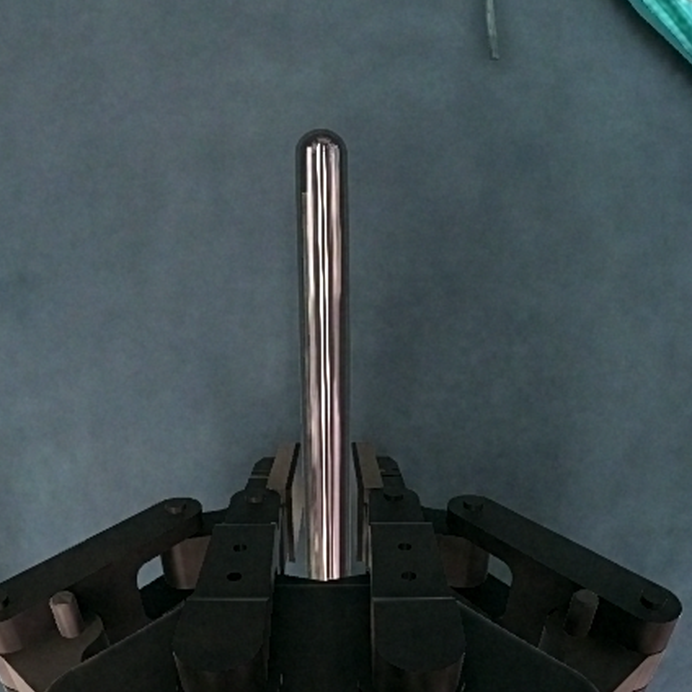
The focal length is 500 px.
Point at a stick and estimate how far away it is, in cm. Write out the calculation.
Pixel: (330, 229)
Endpoints: (298, 354), (350, 353)
Size in the image = √((350 − 298)² + (354 − 353)²) = 52 px
Real size ≈ 1.4 cm
Depth = focal length × real size / size in the image = 500 × 1.4 / 52 = 13.5 cm
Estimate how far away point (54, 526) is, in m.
0.195
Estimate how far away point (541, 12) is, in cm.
12.6
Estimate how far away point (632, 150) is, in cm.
14.0
